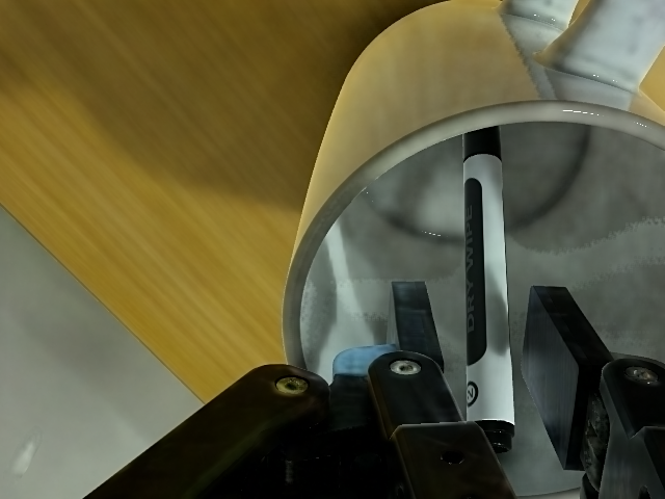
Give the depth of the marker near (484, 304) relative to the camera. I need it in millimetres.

186 millimetres

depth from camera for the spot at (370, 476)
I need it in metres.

0.126 metres

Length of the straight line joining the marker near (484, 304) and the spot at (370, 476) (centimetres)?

7.1 centimetres

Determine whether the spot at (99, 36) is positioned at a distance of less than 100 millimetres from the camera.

no

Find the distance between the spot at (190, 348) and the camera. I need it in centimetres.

30.0 centimetres

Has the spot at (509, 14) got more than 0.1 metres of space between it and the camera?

yes

